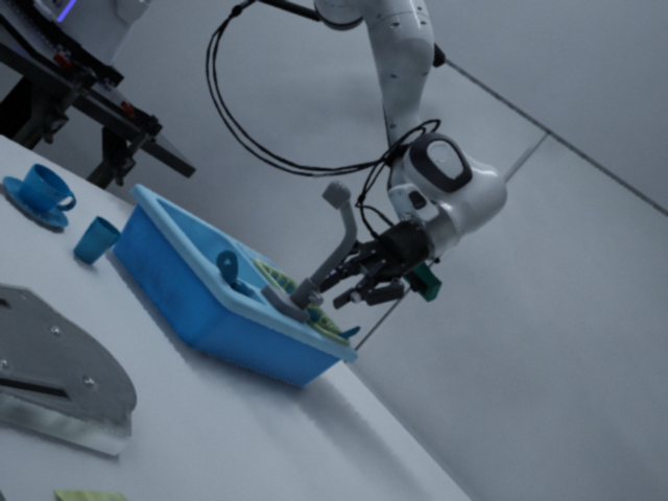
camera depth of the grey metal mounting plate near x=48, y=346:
674 millimetres
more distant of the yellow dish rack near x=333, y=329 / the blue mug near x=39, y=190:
the yellow dish rack
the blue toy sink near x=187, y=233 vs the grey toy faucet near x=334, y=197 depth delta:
184 millimetres
